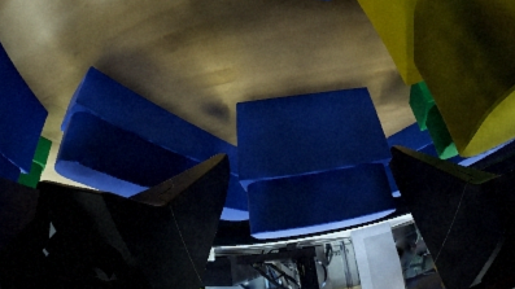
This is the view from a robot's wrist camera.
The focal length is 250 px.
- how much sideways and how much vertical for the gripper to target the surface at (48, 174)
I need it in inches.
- Left: 10.2 inches / down: 2.1 inches
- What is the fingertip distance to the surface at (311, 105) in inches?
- 1.0 inches
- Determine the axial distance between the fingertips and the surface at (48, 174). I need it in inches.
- 1.6 inches
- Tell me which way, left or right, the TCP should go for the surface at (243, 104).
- Left
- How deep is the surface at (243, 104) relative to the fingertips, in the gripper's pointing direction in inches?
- 0.3 inches
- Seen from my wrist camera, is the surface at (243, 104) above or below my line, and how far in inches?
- Up: 1.0 inches
